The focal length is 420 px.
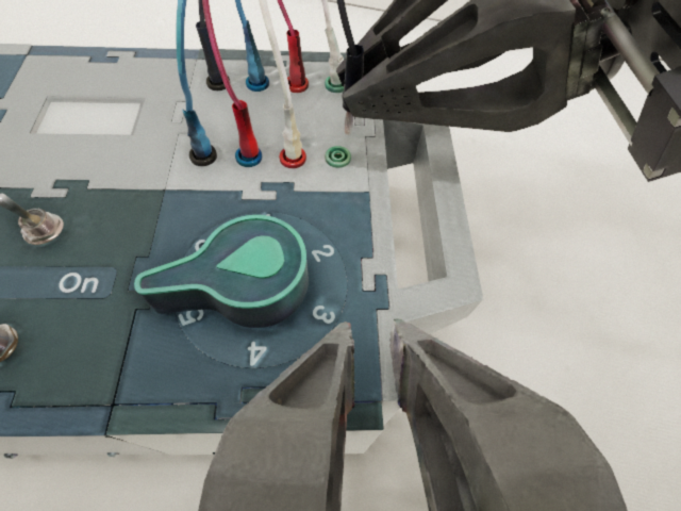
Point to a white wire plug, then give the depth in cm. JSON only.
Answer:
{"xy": [294, 150], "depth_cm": 20.6}

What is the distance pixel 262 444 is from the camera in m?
0.073

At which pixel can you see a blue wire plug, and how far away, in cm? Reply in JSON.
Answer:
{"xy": [197, 131], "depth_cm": 19.7}

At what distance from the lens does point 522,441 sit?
0.239 feet

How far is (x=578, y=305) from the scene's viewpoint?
27.8cm

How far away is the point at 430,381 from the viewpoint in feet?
0.326

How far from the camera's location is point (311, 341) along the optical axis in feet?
0.554

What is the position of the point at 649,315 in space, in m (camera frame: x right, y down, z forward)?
(0.204, 0.040, 0.276)

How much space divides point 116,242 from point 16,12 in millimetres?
391

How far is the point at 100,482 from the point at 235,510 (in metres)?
0.203

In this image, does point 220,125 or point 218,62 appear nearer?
point 218,62

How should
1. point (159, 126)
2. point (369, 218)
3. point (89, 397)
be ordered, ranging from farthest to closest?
point (159, 126) → point (369, 218) → point (89, 397)

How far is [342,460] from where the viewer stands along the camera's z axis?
4.34 inches

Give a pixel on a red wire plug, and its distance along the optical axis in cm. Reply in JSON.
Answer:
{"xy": [296, 65], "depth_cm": 23.0}

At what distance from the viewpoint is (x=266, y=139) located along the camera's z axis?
223 mm

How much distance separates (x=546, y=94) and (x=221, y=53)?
7.51 inches

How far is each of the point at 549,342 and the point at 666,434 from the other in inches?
3.02

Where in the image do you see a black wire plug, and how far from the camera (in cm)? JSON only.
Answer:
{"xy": [352, 72], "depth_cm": 16.9}

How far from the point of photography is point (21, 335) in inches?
6.53

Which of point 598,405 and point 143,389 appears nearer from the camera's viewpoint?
point 143,389

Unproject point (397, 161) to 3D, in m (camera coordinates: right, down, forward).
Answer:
(0.036, -0.059, 0.261)
